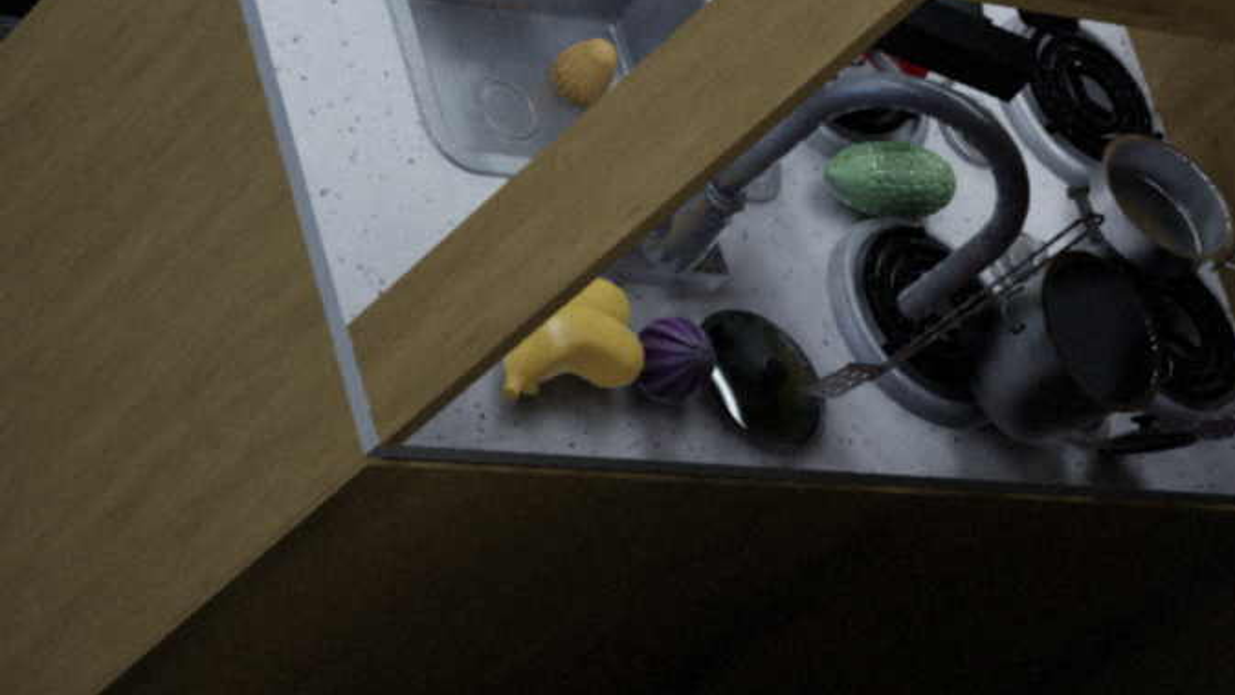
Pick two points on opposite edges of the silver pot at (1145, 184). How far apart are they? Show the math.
Physical size ≈ 8.8 cm
Edge pixels: (1104, 154), (1210, 260)
Size in pixels = √((1210 - 1104)² + (260 - 154)²) = 150 px
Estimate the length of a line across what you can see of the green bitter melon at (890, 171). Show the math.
Physical size ≈ 4.3 cm
Edge pixels: (883, 216), (895, 141)
Size in pixels = √((895 - 883)² + (216 - 141)²) = 76 px
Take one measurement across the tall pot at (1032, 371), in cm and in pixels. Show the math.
Physical size ≈ 11.1 cm
Edge pixels: (983, 410), (1144, 303)
Size in pixels = √((1144 - 983)² + (410 - 303)²) = 193 px
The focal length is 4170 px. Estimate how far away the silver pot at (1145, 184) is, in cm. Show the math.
Depth = focal length · physical size / size in pixels = 4170 · 8.8 / 150 = 244.6 cm
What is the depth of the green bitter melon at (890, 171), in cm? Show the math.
Depth = focal length · physical size / size in pixels = 4170 · 4.3 / 76 = 235.9 cm
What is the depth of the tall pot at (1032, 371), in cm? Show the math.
Depth = focal length · physical size / size in pixels = 4170 · 11.1 / 193 = 239.8 cm
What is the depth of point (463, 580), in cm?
218.7
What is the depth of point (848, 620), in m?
2.409
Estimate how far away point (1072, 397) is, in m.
2.256
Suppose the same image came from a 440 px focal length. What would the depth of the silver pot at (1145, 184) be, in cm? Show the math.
Depth = focal length · physical size / size in pixels = 440 · 8.8 / 150 = 25.8 cm
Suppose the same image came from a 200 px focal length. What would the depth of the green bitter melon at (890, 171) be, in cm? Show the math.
Depth = focal length · physical size / size in pixels = 200 · 4.3 / 76 = 11.3 cm
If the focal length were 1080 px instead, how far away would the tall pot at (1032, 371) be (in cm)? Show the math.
Depth = focal length · physical size / size in pixels = 1080 · 11.1 / 193 = 62.1 cm
